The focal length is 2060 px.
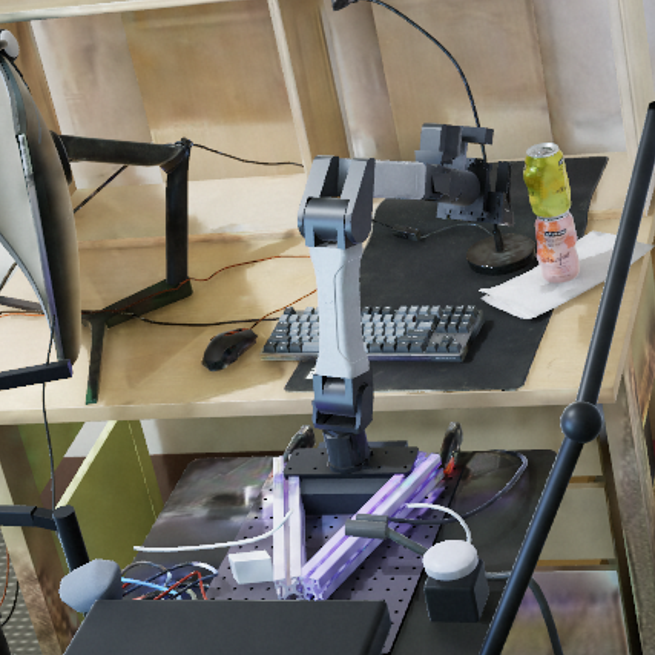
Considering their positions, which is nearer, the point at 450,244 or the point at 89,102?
the point at 450,244

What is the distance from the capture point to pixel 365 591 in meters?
2.855

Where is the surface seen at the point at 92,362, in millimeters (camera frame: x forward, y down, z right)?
(3553, 61, -404)

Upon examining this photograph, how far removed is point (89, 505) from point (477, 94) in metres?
1.126

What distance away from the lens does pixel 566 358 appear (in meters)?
3.279

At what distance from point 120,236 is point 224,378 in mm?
636

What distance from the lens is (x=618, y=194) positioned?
371.5 cm

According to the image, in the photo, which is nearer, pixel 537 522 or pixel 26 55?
pixel 537 522

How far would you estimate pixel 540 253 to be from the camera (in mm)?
3469

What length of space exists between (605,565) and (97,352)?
96.4 centimetres

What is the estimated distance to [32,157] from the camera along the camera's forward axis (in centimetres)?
313.5

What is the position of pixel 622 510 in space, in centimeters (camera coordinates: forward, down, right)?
(346.9, 30.9, 49.8)

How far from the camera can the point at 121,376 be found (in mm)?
3513

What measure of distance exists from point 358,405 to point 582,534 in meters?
0.724

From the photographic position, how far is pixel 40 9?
3.761 meters

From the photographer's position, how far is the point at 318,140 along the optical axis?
12.504ft

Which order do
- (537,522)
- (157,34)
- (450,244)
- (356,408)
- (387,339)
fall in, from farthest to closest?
(157,34)
(450,244)
(387,339)
(356,408)
(537,522)
